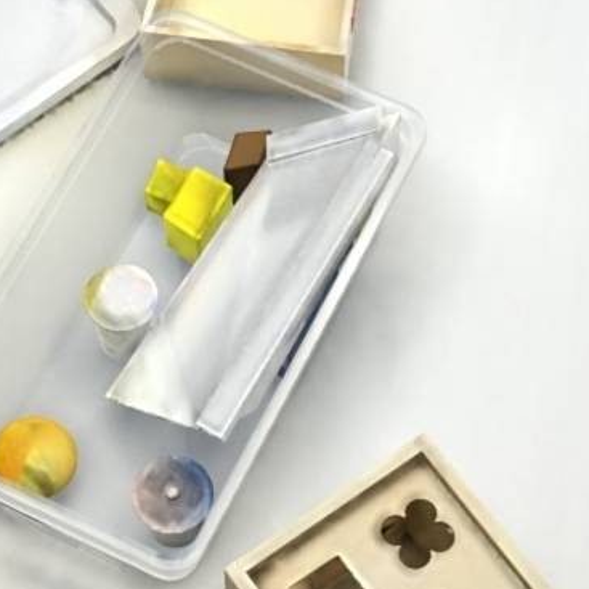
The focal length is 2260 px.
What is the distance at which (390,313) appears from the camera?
1.450m

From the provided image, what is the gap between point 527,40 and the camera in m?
1.538

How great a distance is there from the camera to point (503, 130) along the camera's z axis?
1.508 m

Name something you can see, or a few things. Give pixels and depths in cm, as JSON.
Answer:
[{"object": "small container", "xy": [177, 507], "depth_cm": 134.0}, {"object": "white cup", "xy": [111, 310], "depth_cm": 138.1}, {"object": "white packaging", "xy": [178, 369], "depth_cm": 136.1}]

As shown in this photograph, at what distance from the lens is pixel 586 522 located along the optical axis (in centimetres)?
139.0

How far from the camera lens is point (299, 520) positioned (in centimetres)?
124.2

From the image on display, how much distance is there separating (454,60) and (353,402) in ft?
0.856

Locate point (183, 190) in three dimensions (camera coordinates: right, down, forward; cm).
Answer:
(-7.0, -6.6, 143.6)

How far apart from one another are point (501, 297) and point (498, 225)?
5.2 centimetres

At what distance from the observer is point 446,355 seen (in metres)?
1.438

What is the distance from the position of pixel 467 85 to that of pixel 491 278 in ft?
0.474

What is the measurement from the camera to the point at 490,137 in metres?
1.506

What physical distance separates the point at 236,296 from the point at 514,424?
0.202 m

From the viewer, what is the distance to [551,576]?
137.5 cm

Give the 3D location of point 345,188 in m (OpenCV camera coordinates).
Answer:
(0.030, -0.063, 1.337)
